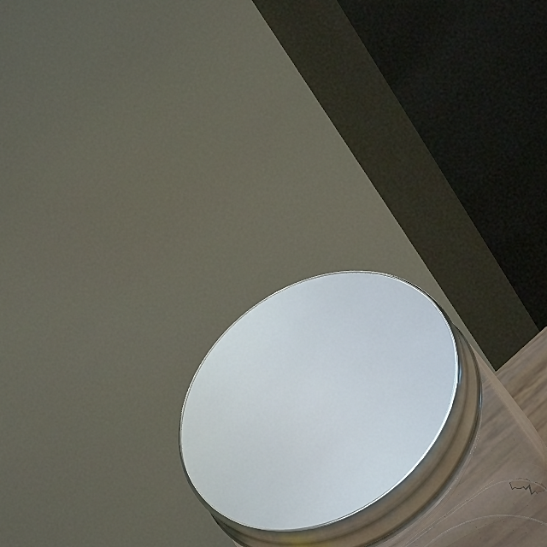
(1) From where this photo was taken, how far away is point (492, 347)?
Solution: Approx. 4.1 ft.
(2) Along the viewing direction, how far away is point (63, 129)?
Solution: Approx. 7.4 ft.
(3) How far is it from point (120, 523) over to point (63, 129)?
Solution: Approx. 1.7 ft.
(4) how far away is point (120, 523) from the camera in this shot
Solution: Approx. 6.2 ft.
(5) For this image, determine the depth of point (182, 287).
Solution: Approx. 6.7 ft.
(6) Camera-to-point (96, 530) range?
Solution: Approx. 6.3 ft.
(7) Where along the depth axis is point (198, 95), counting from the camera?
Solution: Approx. 7.2 ft.
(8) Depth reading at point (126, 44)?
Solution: Approx. 7.5 ft.
